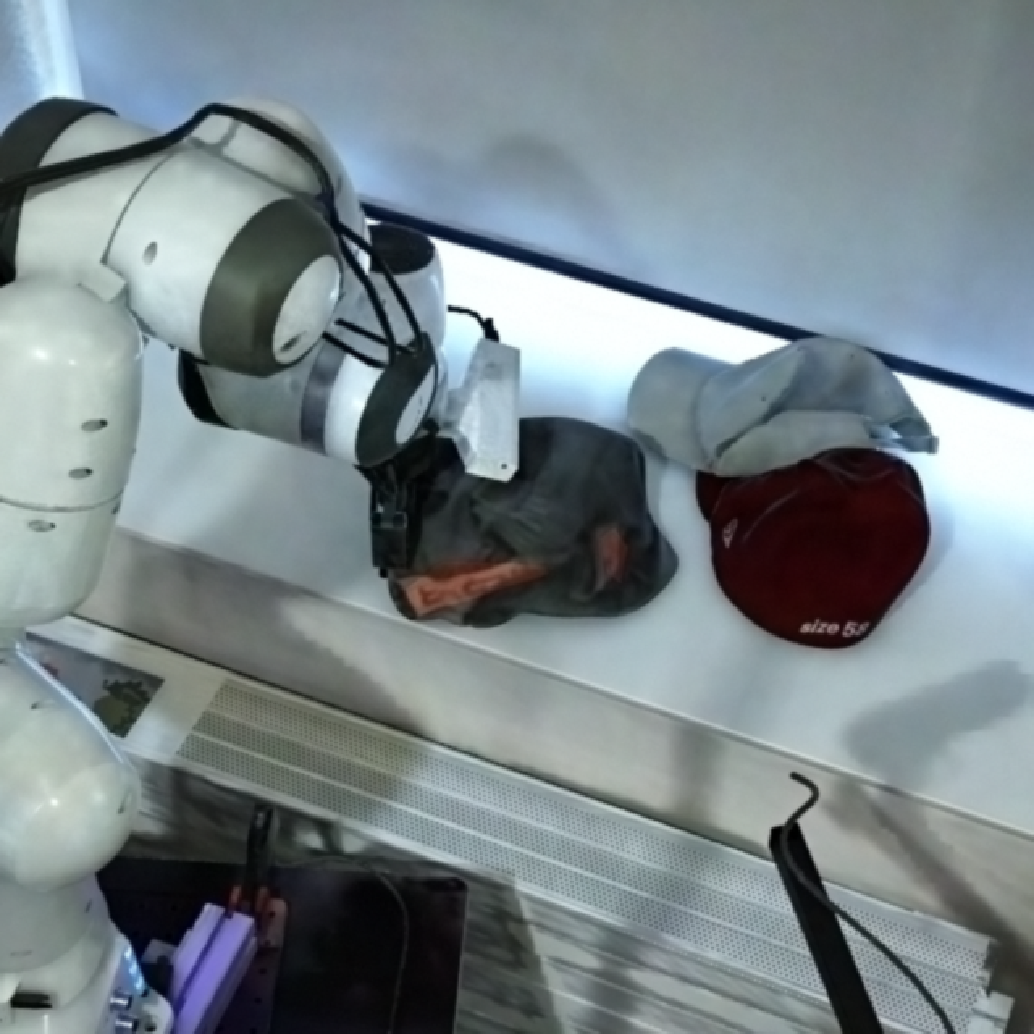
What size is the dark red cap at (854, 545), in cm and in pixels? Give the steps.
True span ~ 18.9 cm
Opposite edges: (714, 568), (930, 533)
Span in pixels = sqrt((930 - 714)**2 + (568 - 533)**2) = 219 px
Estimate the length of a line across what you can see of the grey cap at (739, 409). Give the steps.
True span ~ 25.7 cm
Opposite edges: (627, 418), (911, 396)
Span in pixels = sqrt((911 - 627)**2 + (418 - 396)**2) = 285 px
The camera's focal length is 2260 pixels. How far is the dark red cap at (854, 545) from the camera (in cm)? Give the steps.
Distance from the camera = focal length * true span / span in pixels = 2260 * 18.9 / 219 = 195.0 cm
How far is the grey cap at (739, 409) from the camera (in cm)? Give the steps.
Distance from the camera = focal length * true span / span in pixels = 2260 * 25.7 / 285 = 203.8 cm
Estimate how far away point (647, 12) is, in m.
1.93
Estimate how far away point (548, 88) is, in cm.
202.8
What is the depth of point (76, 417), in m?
1.24
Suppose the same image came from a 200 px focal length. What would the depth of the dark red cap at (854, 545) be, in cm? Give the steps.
Distance from the camera = focal length * true span / span in pixels = 200 * 18.9 / 219 = 17.3 cm
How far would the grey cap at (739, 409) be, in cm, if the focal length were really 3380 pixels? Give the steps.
Distance from the camera = focal length * true span / span in pixels = 3380 * 25.7 / 285 = 304.8 cm
